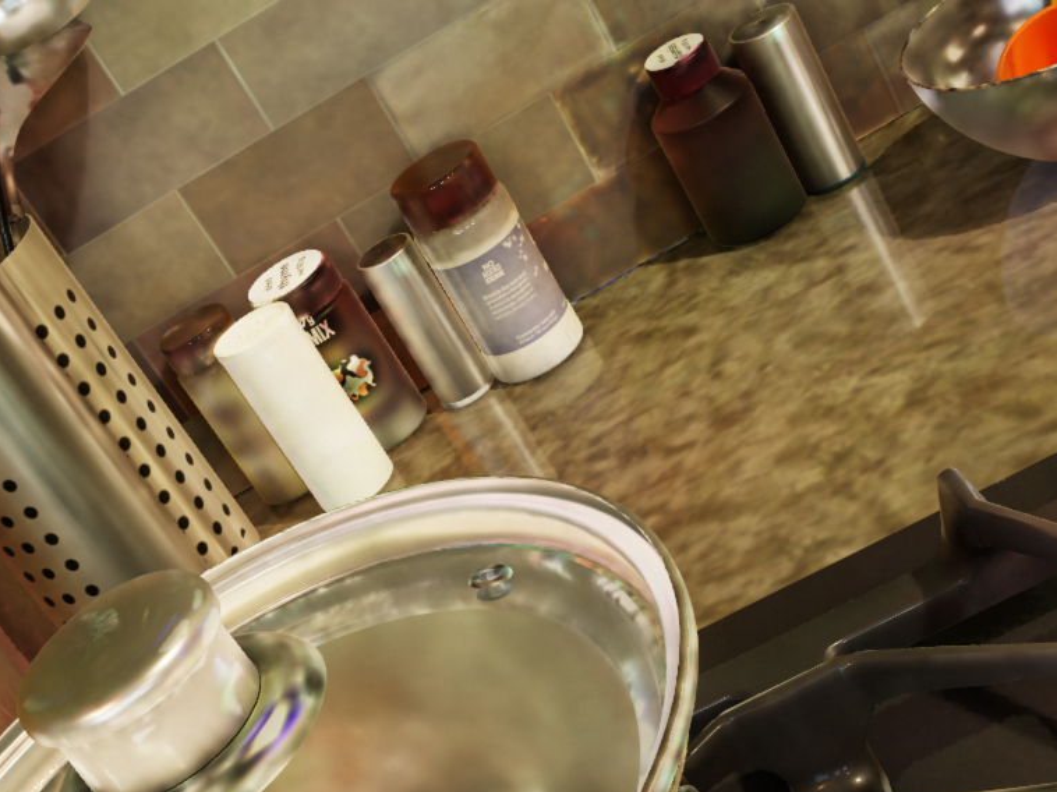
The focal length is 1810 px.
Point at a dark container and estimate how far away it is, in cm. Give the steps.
Pixel: (720, 127)
Edge pixels: (693, 92), (769, 234)
Span in pixels = sqrt((769 - 693)^2 + (234 - 92)^2) = 161 px
Real span: about 7.2 cm
Distance from the camera = focal length * real span / span in pixels = 1810 * 7.2 / 161 = 80.9 cm
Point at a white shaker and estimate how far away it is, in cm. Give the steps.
Pixel: (276, 379)
Edge pixels: (269, 432), (339, 385)
Span in pixels = sqrt((339 - 269)^2 + (432 - 385)^2) = 84 px
Real span: about 3.7 cm
Distance from the camera = focal length * real span / span in pixels = 1810 * 3.7 / 84 = 79.7 cm
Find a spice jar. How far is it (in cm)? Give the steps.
Pixel: (497, 267)
Edge pixels: (458, 314), (546, 262)
Span in pixels = sqrt((546 - 458)^2 + (314 - 262)^2) = 102 px
Real span: about 4.5 cm
Distance from the camera = focal length * real span / span in pixels = 1810 * 4.5 / 102 = 79.9 cm
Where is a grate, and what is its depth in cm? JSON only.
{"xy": [847, 663], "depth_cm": 45.4}
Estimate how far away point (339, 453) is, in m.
0.793
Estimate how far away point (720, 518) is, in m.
0.646
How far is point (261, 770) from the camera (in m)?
0.318
